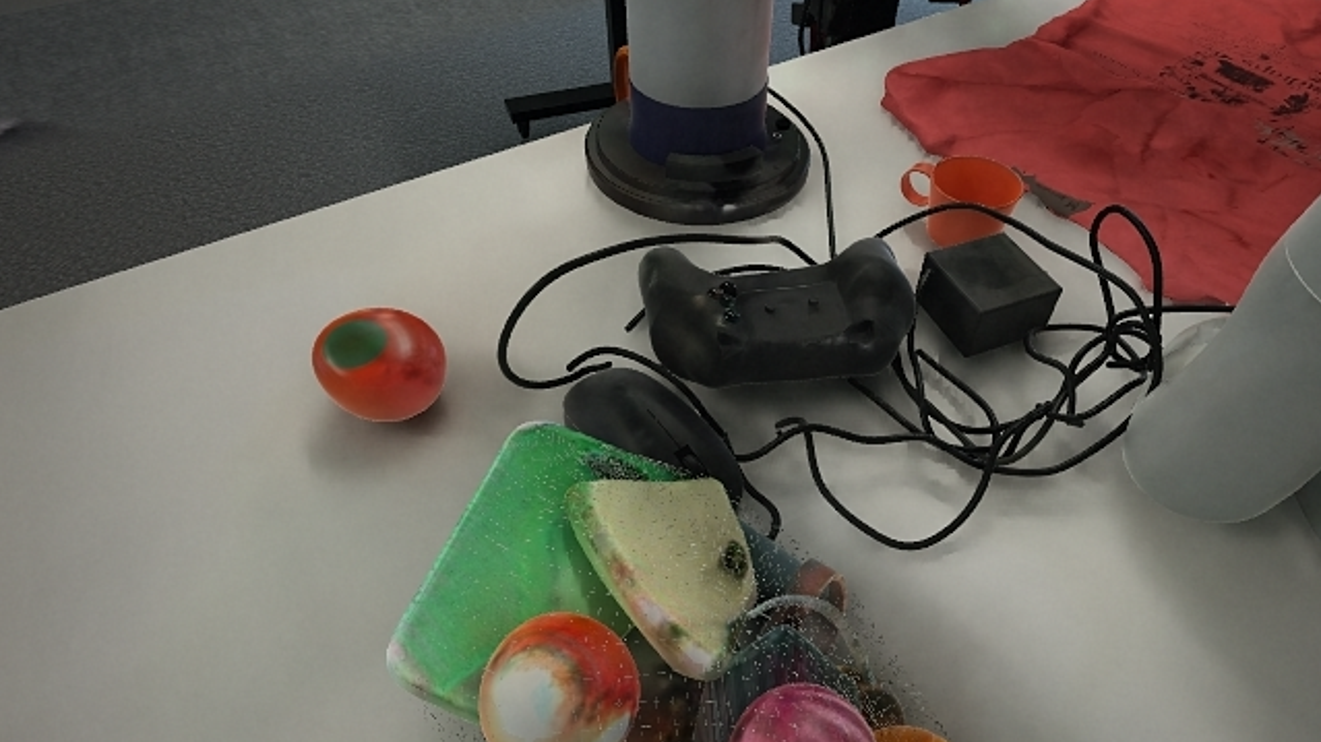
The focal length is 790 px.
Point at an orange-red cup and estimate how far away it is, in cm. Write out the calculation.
Position in the image: (943, 176)
Edge pixels: (901, 176), (1023, 189)
Apparent size = sqrt((1023 - 901)^2 + (189 - 176)^2) = 123 px
Actual size: about 7.7 cm
Distance from the camera = focal length * actual size / apparent size = 790 * 7.7 / 123 = 49.5 cm
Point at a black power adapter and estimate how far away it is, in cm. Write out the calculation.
Position in the image: (980, 319)
Edge pixels: (938, 328), (1027, 255)
Apparent size = sqrt((1027 - 938)^2 + (328 - 255)^2) = 115 px
Actual size: about 6.5 cm
Distance from the camera = focal length * actual size / apparent size = 790 * 6.5 / 115 = 44.7 cm
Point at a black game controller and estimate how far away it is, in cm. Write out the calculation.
Position in the image: (755, 331)
Edge pixels: (647, 319), (915, 308)
Apparent size = sqrt((915 - 647)^2 + (319 - 308)^2) = 268 px
Actual size: about 13.9 cm
Distance from the camera = focal length * actual size / apparent size = 790 * 13.9 / 268 = 41.0 cm
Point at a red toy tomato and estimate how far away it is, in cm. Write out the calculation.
Position in the image: (389, 346)
Edge pixels: (379, 307), (379, 421)
Apparent size = 421 - 307 = 114 px
Actual size: about 5.7 cm
Distance from the camera = focal length * actual size / apparent size = 790 * 5.7 / 114 = 39.5 cm
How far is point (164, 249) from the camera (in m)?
1.605
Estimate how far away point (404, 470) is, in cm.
38.5
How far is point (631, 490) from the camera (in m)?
0.299
